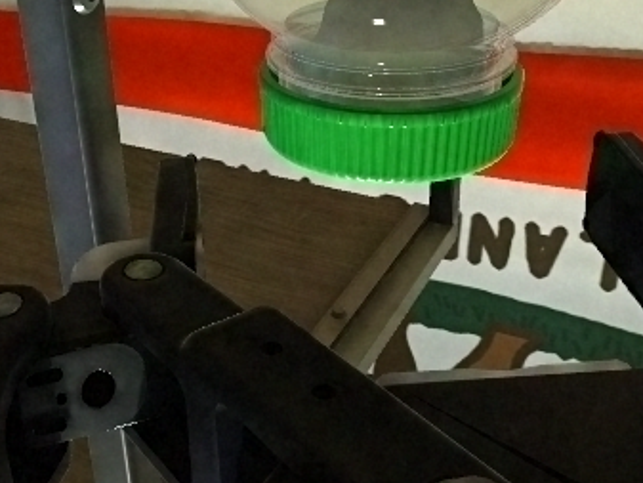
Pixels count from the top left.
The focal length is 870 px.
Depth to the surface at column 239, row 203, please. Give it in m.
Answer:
0.509
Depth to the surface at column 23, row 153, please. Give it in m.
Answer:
0.571
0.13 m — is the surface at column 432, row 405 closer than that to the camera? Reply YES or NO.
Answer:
YES
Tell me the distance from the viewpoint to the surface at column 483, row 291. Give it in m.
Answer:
1.010
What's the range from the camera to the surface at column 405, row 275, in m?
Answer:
0.446
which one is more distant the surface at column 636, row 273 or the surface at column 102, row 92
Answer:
surface at column 102, row 92
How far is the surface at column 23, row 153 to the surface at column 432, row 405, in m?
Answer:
0.525
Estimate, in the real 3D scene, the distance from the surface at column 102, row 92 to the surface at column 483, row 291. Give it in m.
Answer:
0.861
